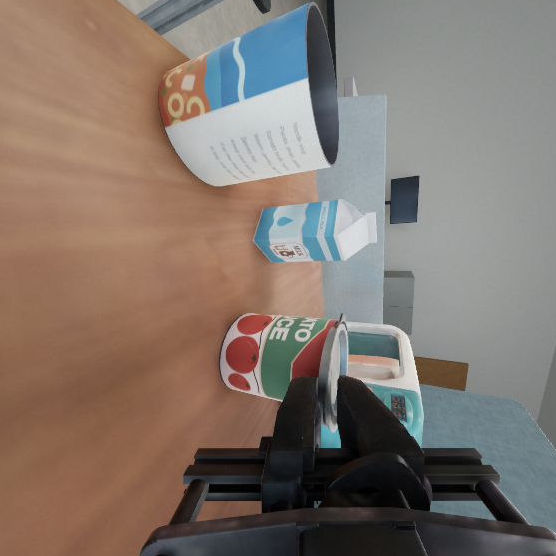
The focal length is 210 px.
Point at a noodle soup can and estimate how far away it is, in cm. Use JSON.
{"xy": [241, 96], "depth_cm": 9.4}
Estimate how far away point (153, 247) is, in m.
0.11
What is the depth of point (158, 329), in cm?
11.2
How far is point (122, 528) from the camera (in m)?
0.10
